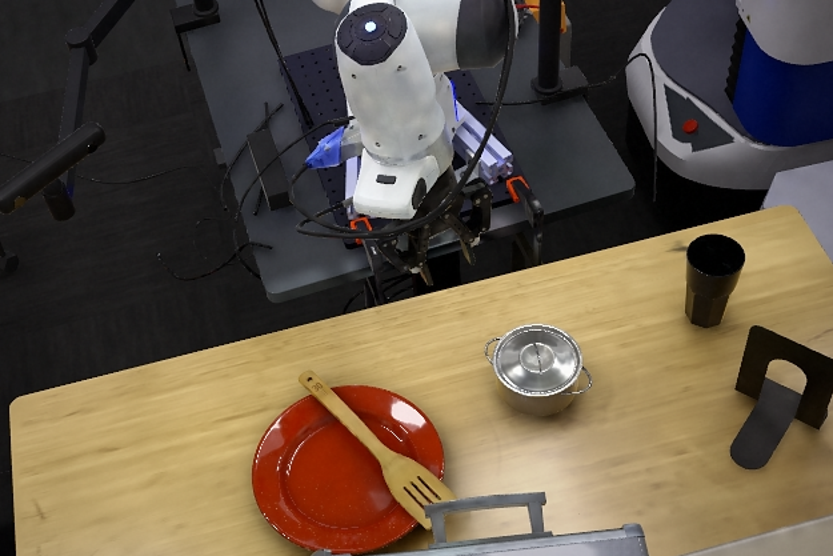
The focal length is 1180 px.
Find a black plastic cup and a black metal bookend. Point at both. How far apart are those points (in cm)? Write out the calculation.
Black plastic cup: at (707, 283), depth: about 158.9 cm
Black metal bookend: at (755, 359), depth: about 153.6 cm
Gap in the image plane: about 10.9 cm
Depth gap = 158.9 - 153.6 = 5.3 cm
Distance = sqrt(gap in the image plane^2 + depth gap^2) = sqrt(10.9^2 + 5.3^2) = 12.1 cm
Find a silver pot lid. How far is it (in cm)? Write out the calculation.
Pixel: (552, 355)
Edges: (491, 360), (582, 360)
Apparent size = 582 - 491 = 91 px
Real size: about 12.1 cm
Depth = focal length * real size / apparent size = 1180 * 12.1 / 91 = 156.9 cm
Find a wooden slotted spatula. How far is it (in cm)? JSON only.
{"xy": [399, 479], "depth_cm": 153.9}
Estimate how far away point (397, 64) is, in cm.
109.9
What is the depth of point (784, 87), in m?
2.25
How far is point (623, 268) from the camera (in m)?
1.76
